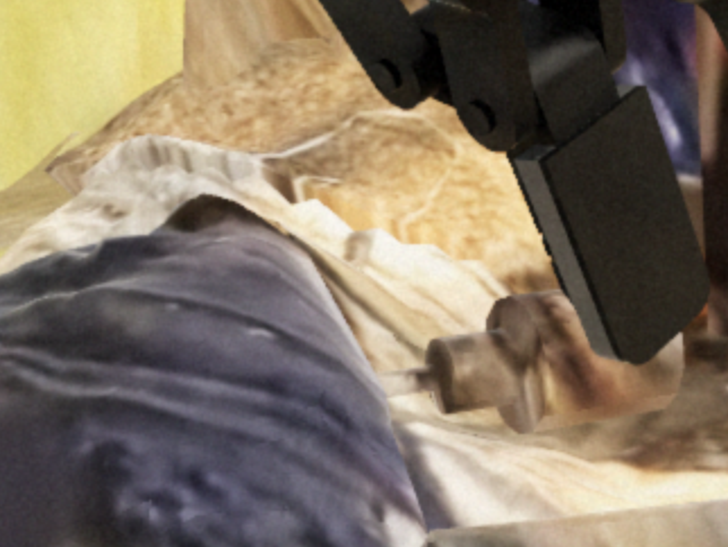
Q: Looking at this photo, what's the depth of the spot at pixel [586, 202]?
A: 172 millimetres.
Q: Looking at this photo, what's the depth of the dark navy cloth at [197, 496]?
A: 286 millimetres.
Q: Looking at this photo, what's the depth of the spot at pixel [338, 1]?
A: 182 millimetres.
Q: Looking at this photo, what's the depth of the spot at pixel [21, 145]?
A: 539 millimetres.
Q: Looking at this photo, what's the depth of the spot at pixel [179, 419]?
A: 300 millimetres.
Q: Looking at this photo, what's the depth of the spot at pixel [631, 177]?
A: 176 millimetres.
